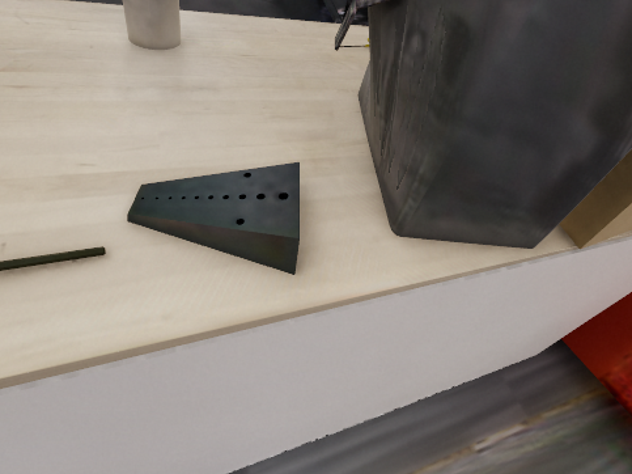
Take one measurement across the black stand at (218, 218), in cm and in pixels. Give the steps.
True size ~ 19.4 cm
Opposite edges: (126, 218), (299, 218)
Size in the image = 299 - 126 = 173 px
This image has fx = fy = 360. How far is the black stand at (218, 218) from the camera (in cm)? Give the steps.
Distance from the camera = focal length * true size / size in the image = 360 * 19.4 / 173 = 40.4 cm
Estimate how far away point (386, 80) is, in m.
0.437
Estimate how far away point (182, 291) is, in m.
0.358
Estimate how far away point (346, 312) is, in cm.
40.2
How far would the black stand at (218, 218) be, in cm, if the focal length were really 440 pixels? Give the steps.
Distance from the camera = focal length * true size / size in the image = 440 * 19.4 / 173 = 49.3 cm
